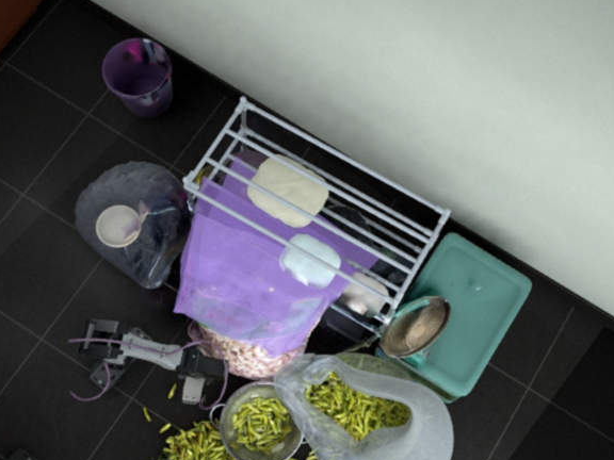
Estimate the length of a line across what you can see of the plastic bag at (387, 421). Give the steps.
Actual size ≈ 44.4 cm
Endpoints: (294, 421), (450, 421)
Apparent size = 450 - 294 = 156 px
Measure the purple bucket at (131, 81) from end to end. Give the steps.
Actual size ≈ 25.2 cm
Endpoints: (115, 45), (169, 105)
Apparent size = sqrt((169 - 115)^2 + (105 - 45)^2) = 81 px
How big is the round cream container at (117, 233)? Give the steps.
Actual size ≈ 12.4 cm
Endpoints: (96, 225), (140, 225)
Apparent size = 140 - 96 = 44 px
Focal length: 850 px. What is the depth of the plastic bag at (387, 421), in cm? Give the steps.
Distance from the camera = focal length * actual size / apparent size = 850 * 44.4 / 156 = 241.9 cm
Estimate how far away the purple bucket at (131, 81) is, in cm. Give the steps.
Distance from the camera = focal length * actual size / apparent size = 850 * 25.2 / 81 = 264.4 cm
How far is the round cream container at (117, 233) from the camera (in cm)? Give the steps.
Distance from the camera = focal length * actual size / apparent size = 850 * 12.4 / 44 = 239.5 cm
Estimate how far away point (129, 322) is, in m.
2.580
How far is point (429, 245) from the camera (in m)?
2.134
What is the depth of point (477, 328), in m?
2.380
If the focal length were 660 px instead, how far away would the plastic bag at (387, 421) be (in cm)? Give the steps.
Distance from the camera = focal length * actual size / apparent size = 660 * 44.4 / 156 = 187.8 cm
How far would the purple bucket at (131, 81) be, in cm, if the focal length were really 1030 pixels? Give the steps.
Distance from the camera = focal length * actual size / apparent size = 1030 * 25.2 / 81 = 320.4 cm
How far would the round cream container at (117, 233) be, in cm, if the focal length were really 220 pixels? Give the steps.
Distance from the camera = focal length * actual size / apparent size = 220 * 12.4 / 44 = 62.0 cm
